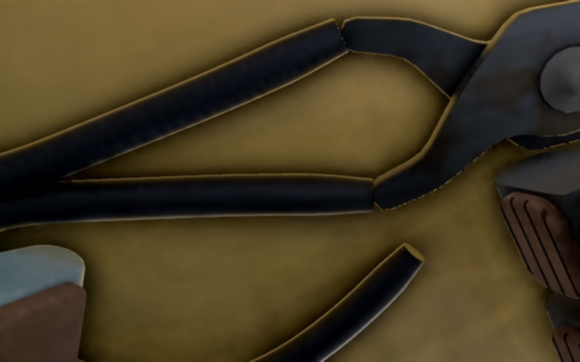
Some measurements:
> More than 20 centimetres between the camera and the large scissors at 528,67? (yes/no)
no
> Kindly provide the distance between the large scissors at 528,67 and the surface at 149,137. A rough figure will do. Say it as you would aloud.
six centimetres
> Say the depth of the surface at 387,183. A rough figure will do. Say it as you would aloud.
twelve centimetres
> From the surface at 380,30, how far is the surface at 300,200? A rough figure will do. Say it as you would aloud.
three centimetres
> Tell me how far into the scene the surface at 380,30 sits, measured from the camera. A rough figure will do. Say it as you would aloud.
eleven centimetres
